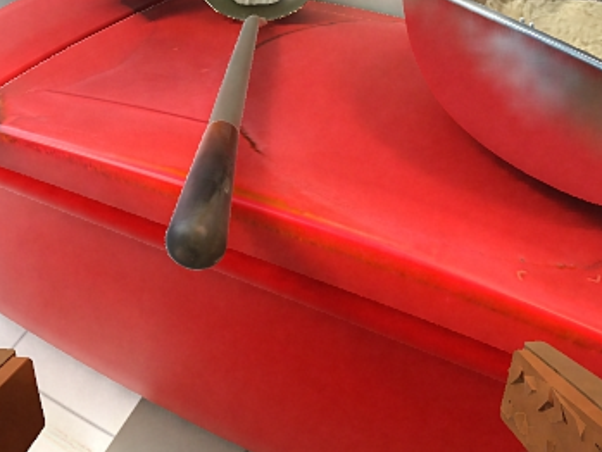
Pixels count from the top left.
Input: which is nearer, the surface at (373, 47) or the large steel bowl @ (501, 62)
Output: The large steel bowl @ (501, 62) sits closer.
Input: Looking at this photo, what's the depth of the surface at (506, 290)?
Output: 25.2 cm, roughly.
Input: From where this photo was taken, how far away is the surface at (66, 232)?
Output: I'd say 44.1 cm.
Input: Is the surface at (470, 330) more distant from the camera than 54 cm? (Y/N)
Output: N
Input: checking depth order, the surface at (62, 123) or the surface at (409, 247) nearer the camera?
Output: The surface at (409, 247) is the nearer one.
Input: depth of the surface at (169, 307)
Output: About 45.3 cm.
